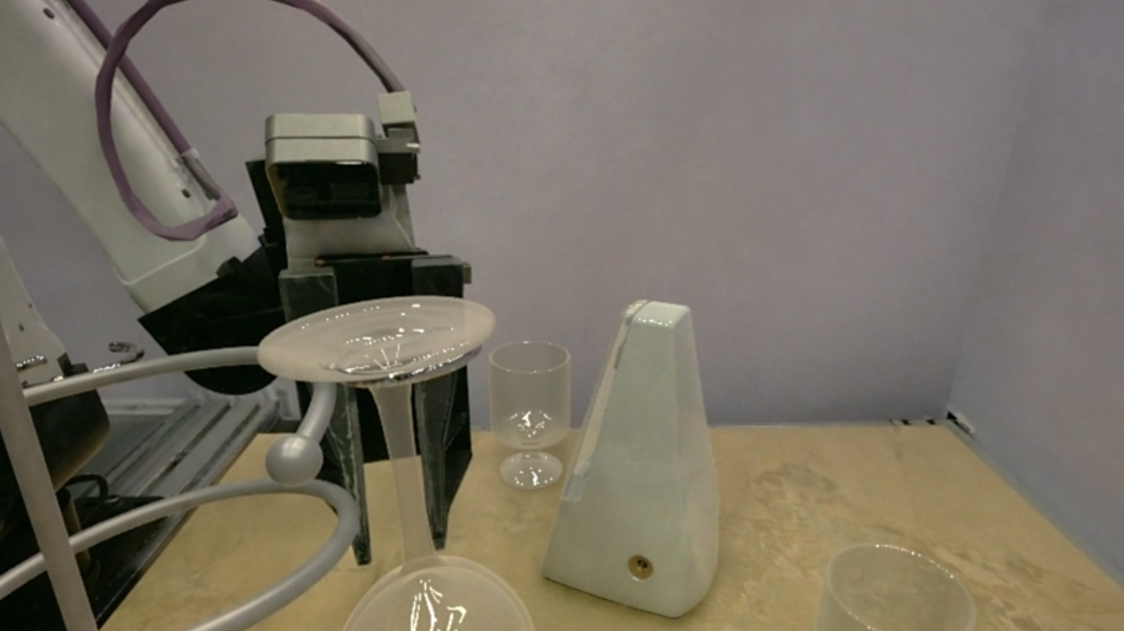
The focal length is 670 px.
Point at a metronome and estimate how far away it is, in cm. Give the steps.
Position in the image: (622, 531)
Opposite edges: (617, 603), (695, 340)
Size in pixels = √((695 − 617)² + (603 − 340)²) = 274 px
Physical size ≈ 18.6 cm
Distance from the camera = focal length × physical size ÷ size in pixels = 670 × 18.6 ÷ 274 = 45.5 cm
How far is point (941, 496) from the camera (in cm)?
59.7
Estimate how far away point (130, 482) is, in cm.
56.4
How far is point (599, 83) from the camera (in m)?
0.63
